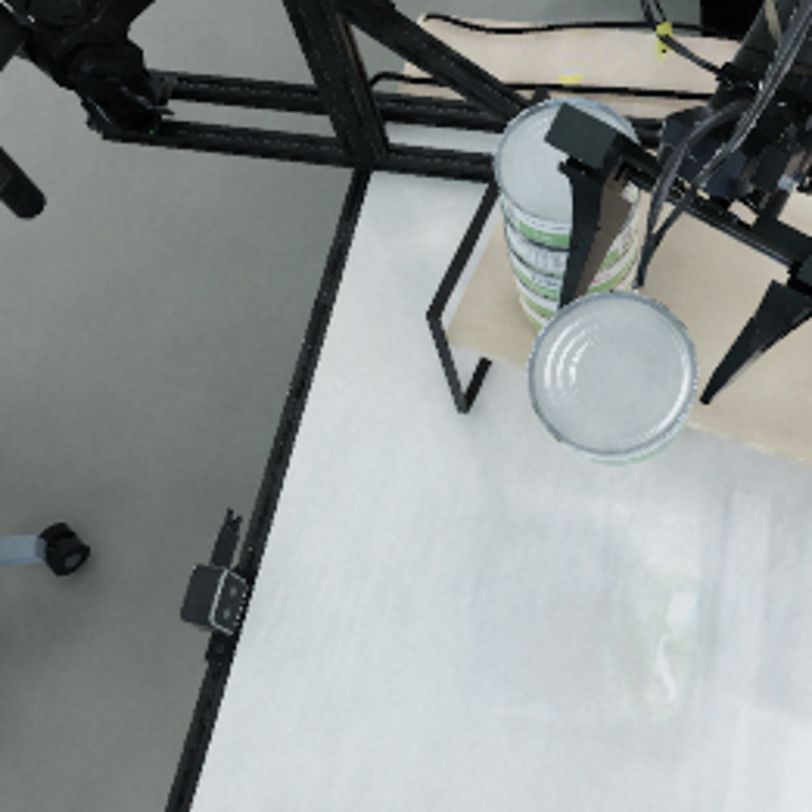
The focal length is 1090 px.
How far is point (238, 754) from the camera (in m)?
0.834
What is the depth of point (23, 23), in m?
0.920
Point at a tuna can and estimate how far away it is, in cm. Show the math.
Location: (636, 393)
Edges: (554, 316), (676, 438)
Apparent size = sqrt((676 - 554)^2 + (438 - 316)^2) = 173 px
True size ≈ 8.8 cm
Distance = focal length * true size / apparent size = 1090 * 8.8 / 173 = 55.4 cm
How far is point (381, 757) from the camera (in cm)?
82.0
